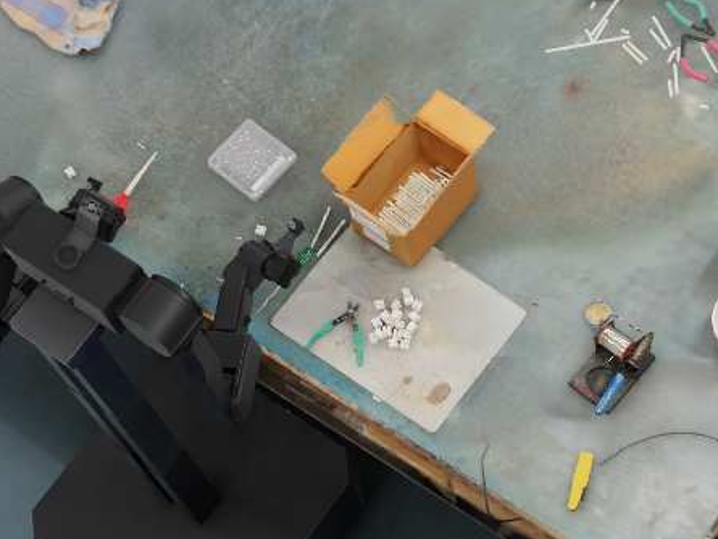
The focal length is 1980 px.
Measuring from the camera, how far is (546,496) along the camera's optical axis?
13.038 ft

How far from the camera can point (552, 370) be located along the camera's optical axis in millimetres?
4085

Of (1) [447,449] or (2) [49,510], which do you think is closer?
(1) [447,449]

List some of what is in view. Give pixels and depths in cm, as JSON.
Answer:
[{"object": "grey board", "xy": [452, 341], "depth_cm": 414.9}, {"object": "black soldering iron stand", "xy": [631, 354], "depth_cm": 397.4}, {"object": "cardboard box", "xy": [426, 139], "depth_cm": 424.7}, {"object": "translucent plastic box", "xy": [252, 163], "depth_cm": 438.6}, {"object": "green handled wire cutters", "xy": [360, 349], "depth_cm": 416.7}]

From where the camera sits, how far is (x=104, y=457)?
187.65 inches

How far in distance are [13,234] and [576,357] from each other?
1183 millimetres

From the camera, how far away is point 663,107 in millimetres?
4296

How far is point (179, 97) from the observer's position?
452.3 centimetres

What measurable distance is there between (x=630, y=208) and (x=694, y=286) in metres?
0.226

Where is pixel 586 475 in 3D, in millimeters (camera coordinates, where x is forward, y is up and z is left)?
(3960, -411, -455)

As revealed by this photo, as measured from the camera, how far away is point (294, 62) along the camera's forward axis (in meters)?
4.510

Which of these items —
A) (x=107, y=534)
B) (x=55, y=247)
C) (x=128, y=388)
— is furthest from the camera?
(x=107, y=534)

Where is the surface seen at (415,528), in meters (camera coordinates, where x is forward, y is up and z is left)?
(4.818, -0.630, -0.137)

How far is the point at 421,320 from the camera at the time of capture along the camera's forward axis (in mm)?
4182

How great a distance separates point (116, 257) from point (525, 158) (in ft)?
3.456

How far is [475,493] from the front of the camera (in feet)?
14.325

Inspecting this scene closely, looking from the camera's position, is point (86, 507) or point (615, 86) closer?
point (615, 86)

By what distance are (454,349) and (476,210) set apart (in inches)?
12.81
